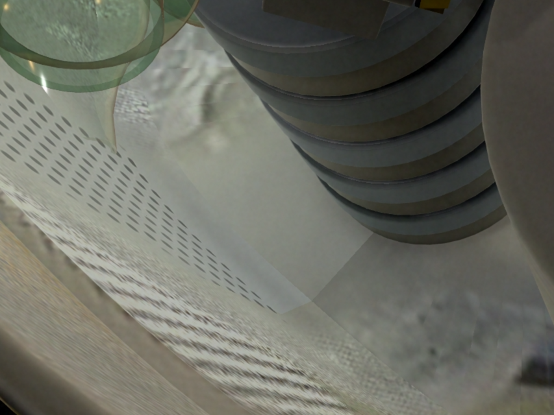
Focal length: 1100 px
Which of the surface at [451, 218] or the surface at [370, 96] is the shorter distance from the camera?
the surface at [370, 96]
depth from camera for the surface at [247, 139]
15.8 inches
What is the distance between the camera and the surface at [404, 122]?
11.2 inches
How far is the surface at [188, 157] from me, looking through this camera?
16.0 inches
